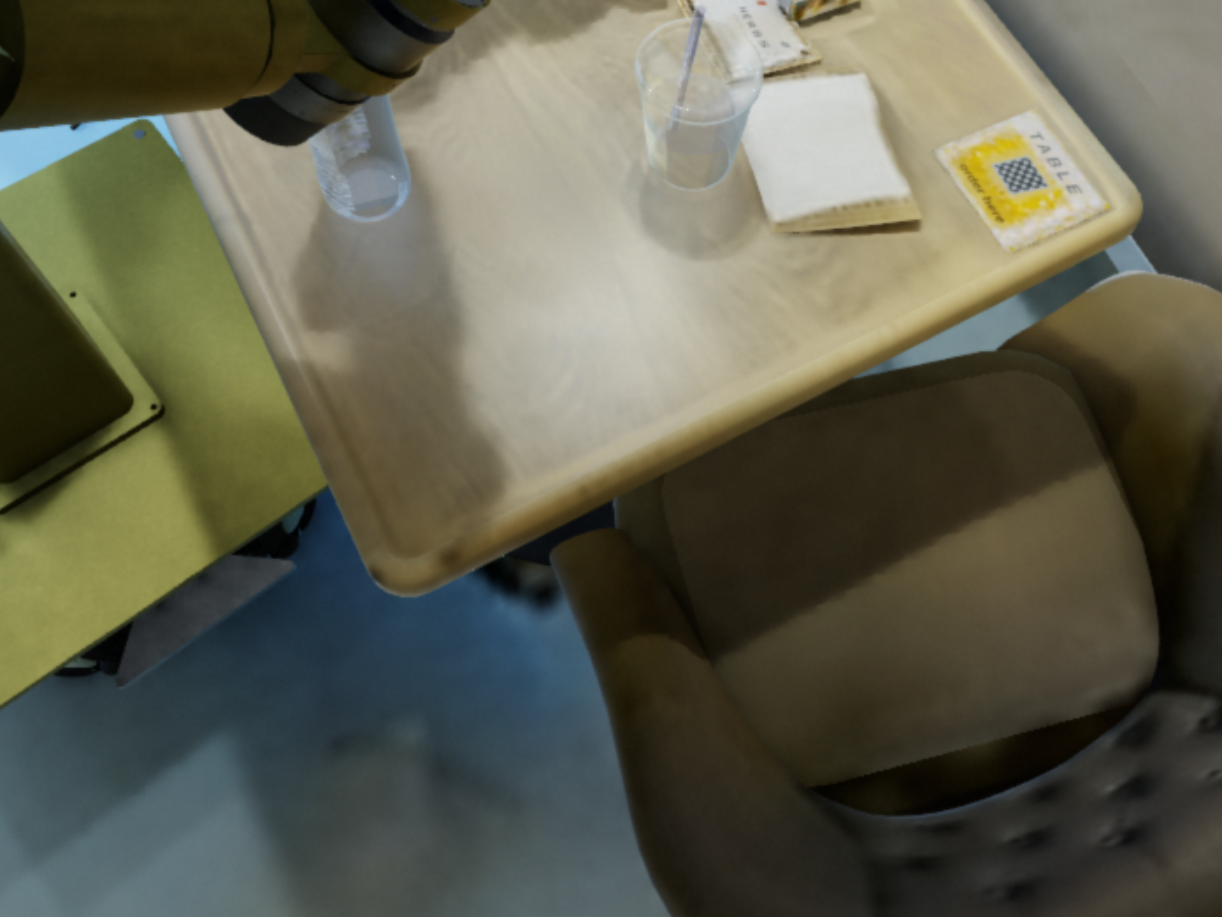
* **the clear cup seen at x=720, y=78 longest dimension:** 13 cm
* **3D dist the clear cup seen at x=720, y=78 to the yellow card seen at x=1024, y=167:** 28 cm
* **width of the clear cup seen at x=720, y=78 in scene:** 9 cm
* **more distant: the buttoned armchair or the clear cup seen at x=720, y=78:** the buttoned armchair
